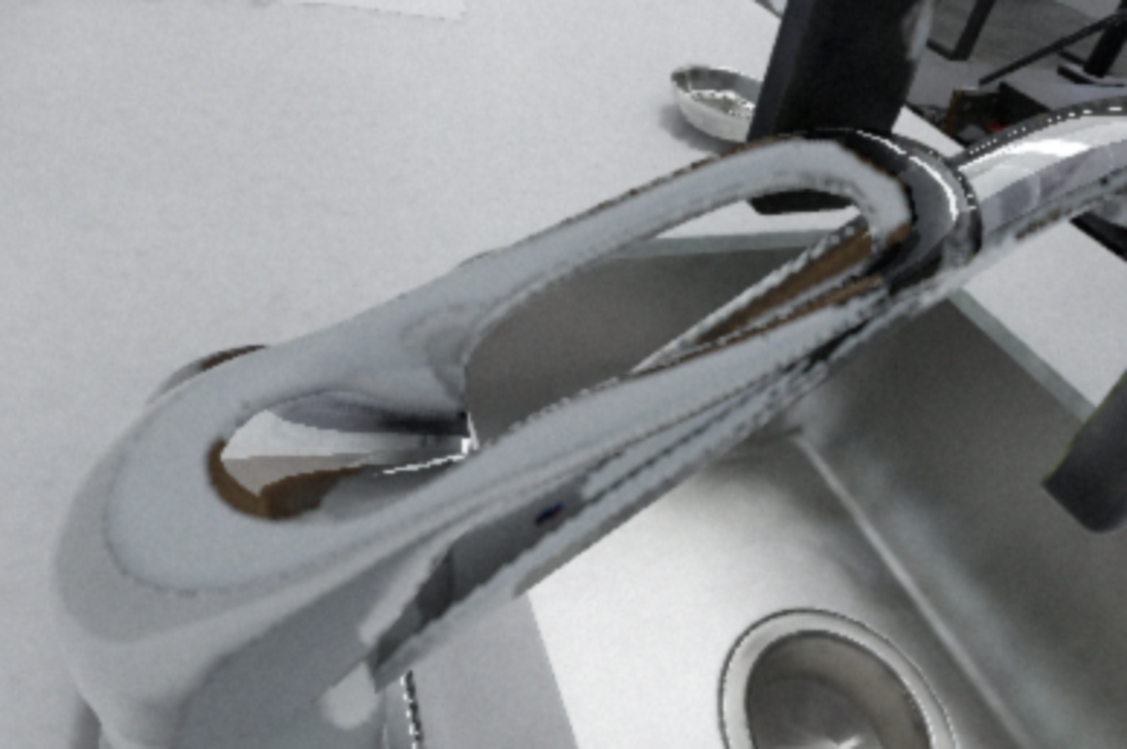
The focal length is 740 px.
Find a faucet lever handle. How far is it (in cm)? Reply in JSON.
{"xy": [187, 529], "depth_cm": 8.5}
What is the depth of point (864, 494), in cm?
46.1
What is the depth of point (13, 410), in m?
0.211
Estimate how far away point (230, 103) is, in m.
0.374
